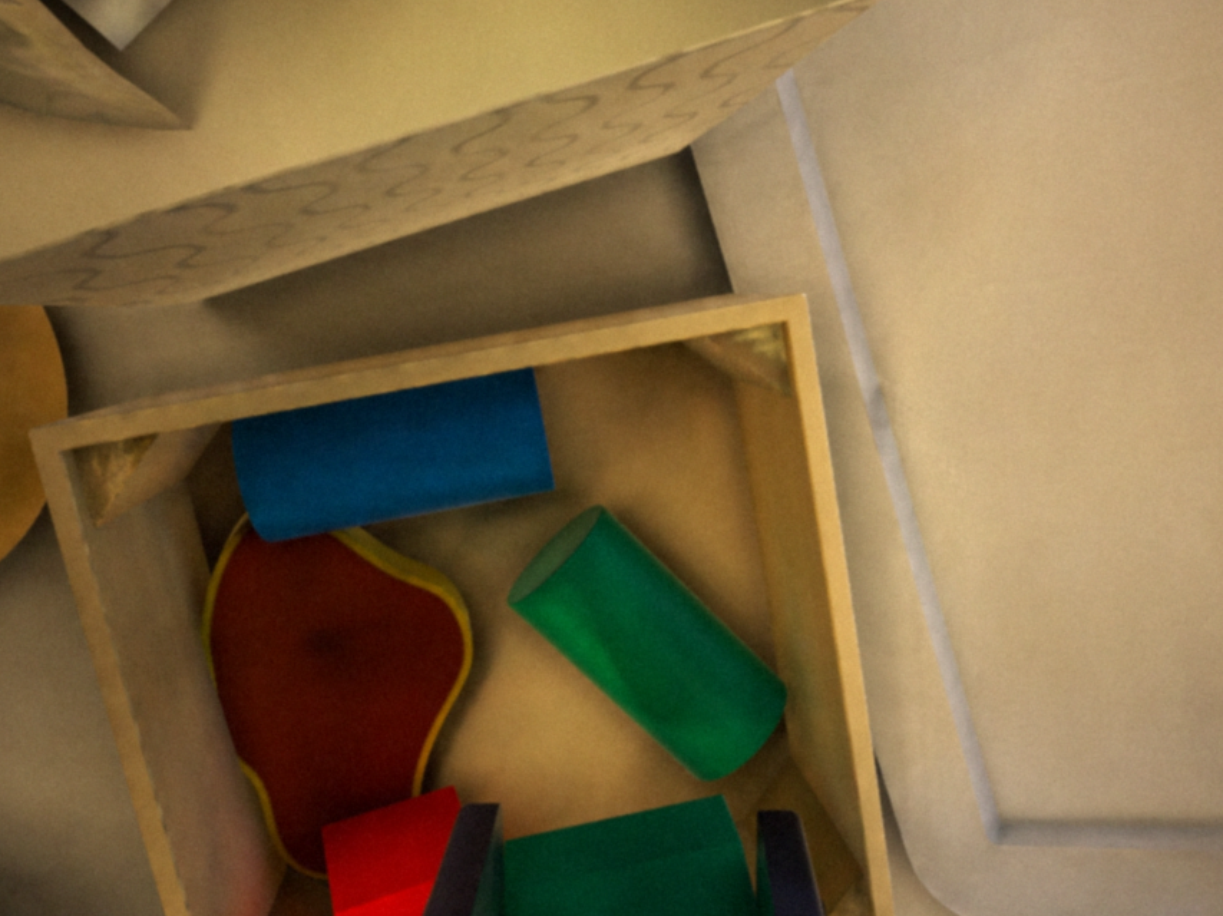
[request] Can you estimate how wide the green cylinder located at 661,691 actually is?
[reply] About 2.8 centimeters
[request] Can you tell how far the green cylinder located at 661,691 is from the camera?
[reply] About 22.3 centimeters
[request] The green cylinder located at 661,691 length?
[reply] About 6.3 centimeters
